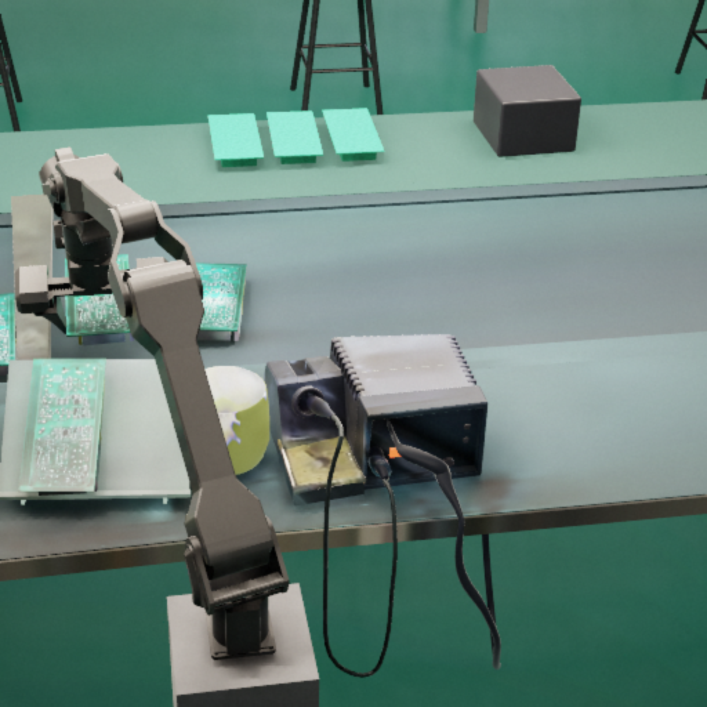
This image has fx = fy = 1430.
I want to know how far point [238, 526] is from the camera.
139 cm

For this image, is the green circuit board at pixel [58, 414] less than 90 cm away from the camera? Return a boolean.
false

Estimate how far from the lens point [495, 136] is.
241 cm

Now determine: point [209, 264] or point [319, 478], which is farther from the camera?
point [209, 264]

Under 350 cm from the camera, point [182, 318]? Return a boolean.
true

Camera-to-point [526, 105] range?
237 cm

Find the depth of point [278, 428].
169 cm

